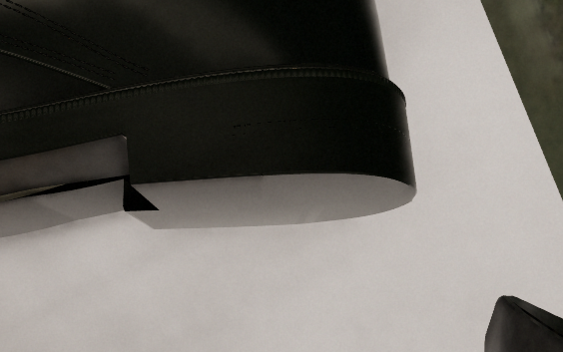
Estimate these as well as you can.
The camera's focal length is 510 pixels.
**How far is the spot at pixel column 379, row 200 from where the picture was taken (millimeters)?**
158 millimeters from the camera.

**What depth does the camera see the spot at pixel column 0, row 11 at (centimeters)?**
Depth: 13.1 centimeters.

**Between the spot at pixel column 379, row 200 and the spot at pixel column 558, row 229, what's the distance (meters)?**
They're about 0.143 meters apart.

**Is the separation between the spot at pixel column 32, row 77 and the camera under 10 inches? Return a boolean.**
True

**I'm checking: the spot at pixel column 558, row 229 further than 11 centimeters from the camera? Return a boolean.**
True

